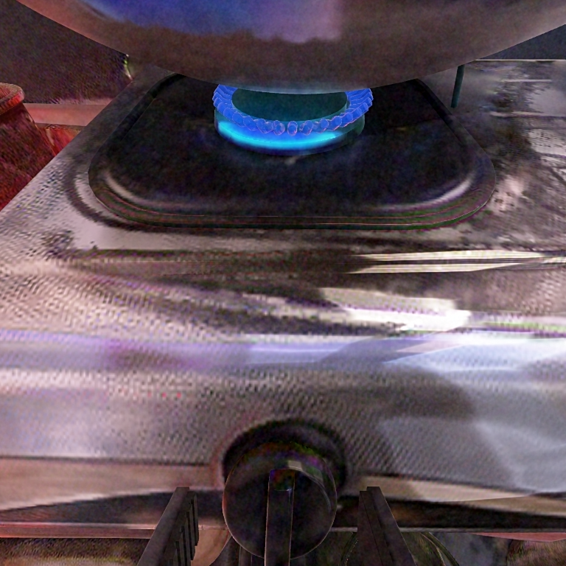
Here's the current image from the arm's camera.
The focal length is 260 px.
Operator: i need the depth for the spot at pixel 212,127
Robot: Its depth is about 0.17 metres.
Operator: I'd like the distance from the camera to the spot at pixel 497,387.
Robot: It's roughly 0.09 metres from the lens.
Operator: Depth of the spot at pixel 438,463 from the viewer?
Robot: Its depth is about 0.10 metres.
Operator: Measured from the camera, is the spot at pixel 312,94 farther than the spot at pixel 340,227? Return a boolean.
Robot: true
